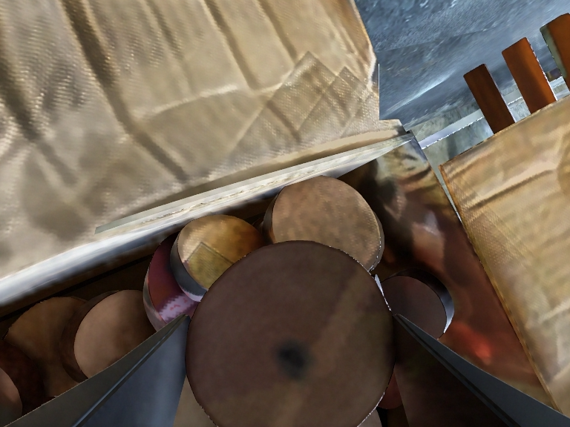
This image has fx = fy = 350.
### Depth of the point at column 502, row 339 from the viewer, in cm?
Roughly 23.0 cm from the viewpoint.

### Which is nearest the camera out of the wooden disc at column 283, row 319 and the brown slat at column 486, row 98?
Looks like the wooden disc.

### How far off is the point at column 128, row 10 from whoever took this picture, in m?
0.175 m.

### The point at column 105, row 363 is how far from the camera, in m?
0.195 m or so.

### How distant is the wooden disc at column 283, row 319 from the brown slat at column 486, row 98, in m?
About 0.835 m.

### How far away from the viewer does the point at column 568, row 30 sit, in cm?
That's 64.5 cm.

